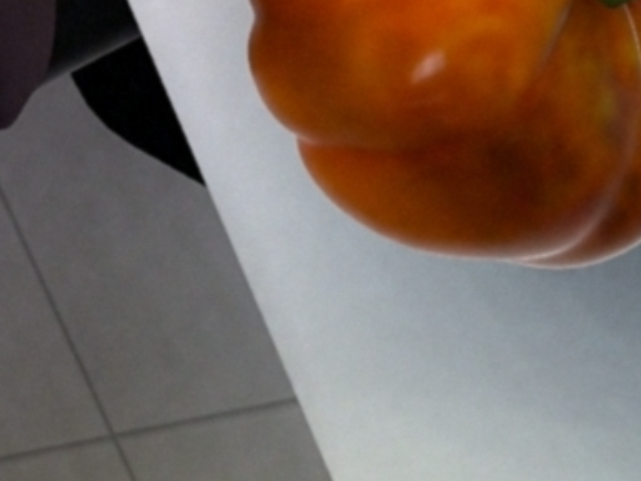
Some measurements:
Operator: I'd like the distance from the camera to the surface at 457,302. Use centimetres. No need to be exact. Use a full sentence.
Robot: The estimated depth of the surface at 457,302 from the camera is 31 centimetres.
Operator: What depth does the camera see the surface at 305,263 at? Use centimetres. No need to be exact. Use a full sentence.
Robot: The surface at 305,263 lies at roughly 32 centimetres from the camera.
Operator: distance from camera to the surface at 257,438? Use centimetres. No need to be exact. Use a full sentence.
Robot: The camera depth at the surface at 257,438 is 132 centimetres.
Operator: What's the z-distance of the surface at 227,253 from the camera? Use centimetres. No need to be exact. Use a full sentence.
Robot: By my estimate, the surface at 227,253 is 126 centimetres from the camera.
Operator: I'd like the distance from the camera to the surface at 52,167. Use centimetres. No need to be exact. Use a full sentence.
Robot: The camera is separated from the surface at 52,167 by 130 centimetres.
Operator: Which is farther out, the surface at 322,177 or the surface at 240,50? Use a full sentence.
Robot: When the surface at 322,177 and the surface at 240,50 are compared by camera distance, the farther is the surface at 240,50.
Operator: Distance between the surface at 457,302 and the surface at 257,438 please
Use centimetres. No need to be exact. Use a full sentence.
Robot: The segment joining the surface at 457,302 and the surface at 257,438 has a length of 103 centimetres.
